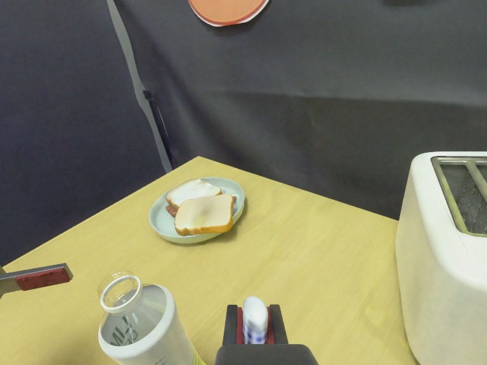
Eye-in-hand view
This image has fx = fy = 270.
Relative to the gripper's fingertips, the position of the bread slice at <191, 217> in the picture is higher.
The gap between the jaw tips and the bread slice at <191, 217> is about 39 centimeters.
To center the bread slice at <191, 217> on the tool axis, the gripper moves 10 centimeters to the left and 8 centimeters down.
